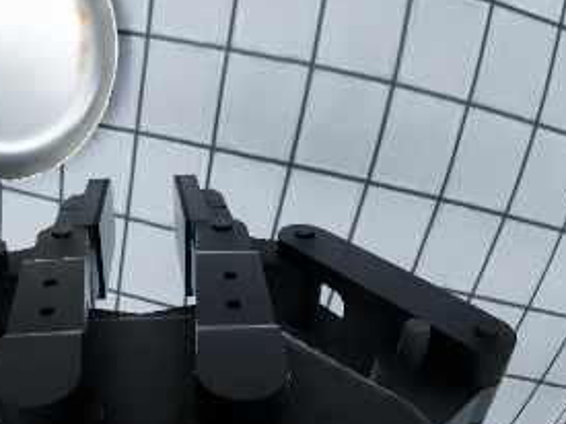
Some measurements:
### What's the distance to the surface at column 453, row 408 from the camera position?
78 mm

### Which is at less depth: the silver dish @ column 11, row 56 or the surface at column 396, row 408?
the surface at column 396, row 408

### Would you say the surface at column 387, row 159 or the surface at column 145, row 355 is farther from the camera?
the surface at column 387, row 159

